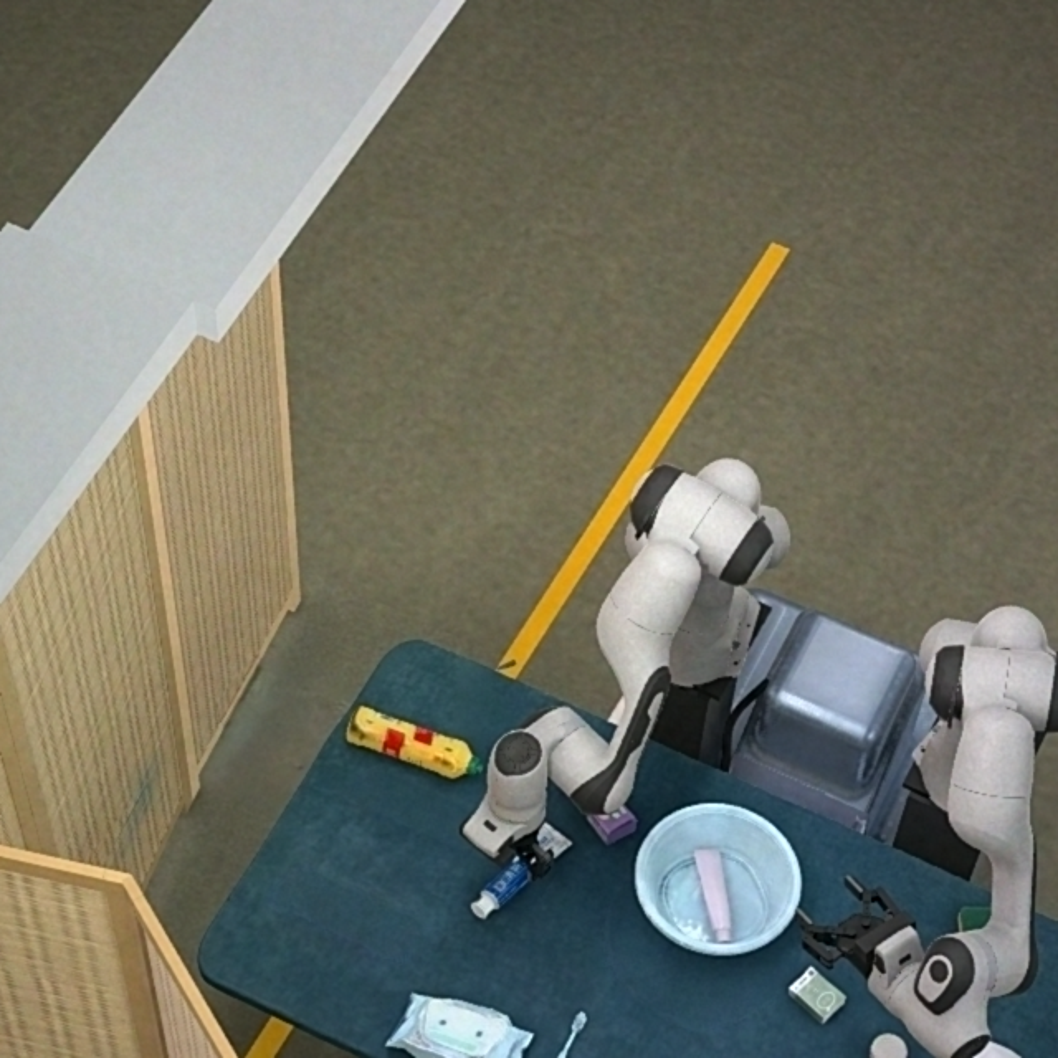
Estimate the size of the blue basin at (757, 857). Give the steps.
Real size: about 25.9 cm
Edges: (634, 879), (801, 879)
Size in the image = 801 - 634 = 167 px
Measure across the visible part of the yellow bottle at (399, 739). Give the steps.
Real size: about 20.1 cm
Edges: (350, 722), (467, 763)
Size in the image = sqrt((467 - 350)^2 + (763 - 722)^2) = 124 px
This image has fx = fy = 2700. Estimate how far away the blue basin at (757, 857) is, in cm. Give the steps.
Distance = focal length * real size / size in the image = 2700 * 25.9 / 167 = 418.7 cm
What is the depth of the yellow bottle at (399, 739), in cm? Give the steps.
Distance = focal length * real size / size in the image = 2700 * 20.1 / 124 = 437.7 cm
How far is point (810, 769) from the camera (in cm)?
455.6
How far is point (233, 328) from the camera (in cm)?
449.4
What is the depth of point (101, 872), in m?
3.240
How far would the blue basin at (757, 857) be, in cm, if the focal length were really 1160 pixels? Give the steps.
Distance = focal length * real size / size in the image = 1160 * 25.9 / 167 = 179.9 cm
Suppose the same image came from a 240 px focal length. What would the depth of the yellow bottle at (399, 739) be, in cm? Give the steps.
Distance = focal length * real size / size in the image = 240 * 20.1 / 124 = 38.9 cm
